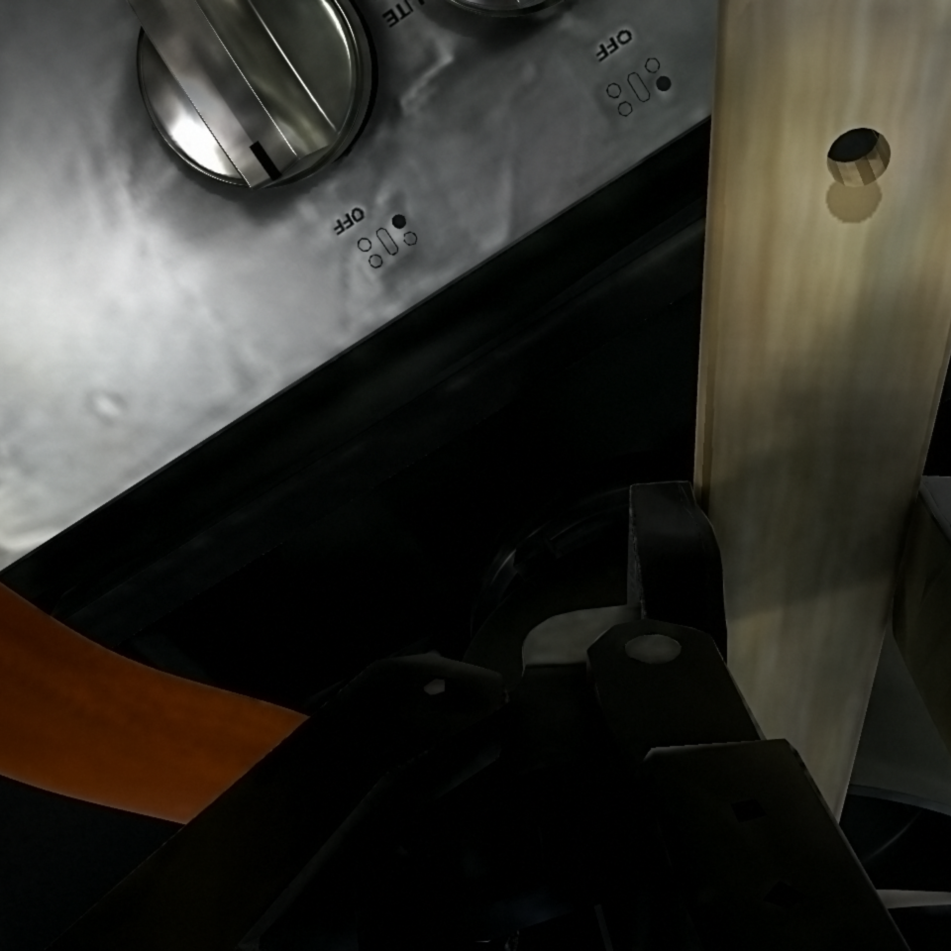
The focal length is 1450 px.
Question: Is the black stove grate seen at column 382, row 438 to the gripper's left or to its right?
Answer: left

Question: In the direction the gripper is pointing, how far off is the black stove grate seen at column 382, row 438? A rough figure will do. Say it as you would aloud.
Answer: eighteen centimetres

